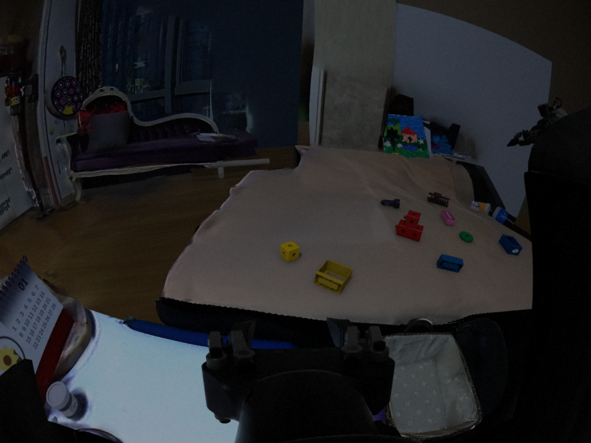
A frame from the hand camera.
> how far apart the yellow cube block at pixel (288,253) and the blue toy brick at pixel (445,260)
384 mm.
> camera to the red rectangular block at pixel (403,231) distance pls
681 mm.
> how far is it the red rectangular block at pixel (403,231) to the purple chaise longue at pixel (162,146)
1704 mm.
